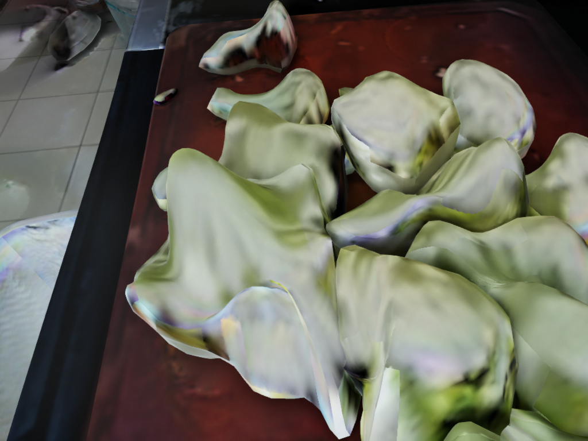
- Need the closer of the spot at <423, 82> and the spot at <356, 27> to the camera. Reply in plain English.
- The spot at <423, 82>.
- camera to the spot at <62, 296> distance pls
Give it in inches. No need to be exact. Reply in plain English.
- I'd estimate 8 inches.
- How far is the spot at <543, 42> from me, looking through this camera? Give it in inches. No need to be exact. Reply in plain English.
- Estimated at 11 inches.
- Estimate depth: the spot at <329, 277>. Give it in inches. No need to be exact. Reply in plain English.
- Maybe 6 inches.
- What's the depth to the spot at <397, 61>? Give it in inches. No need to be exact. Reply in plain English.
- It's 11 inches away.
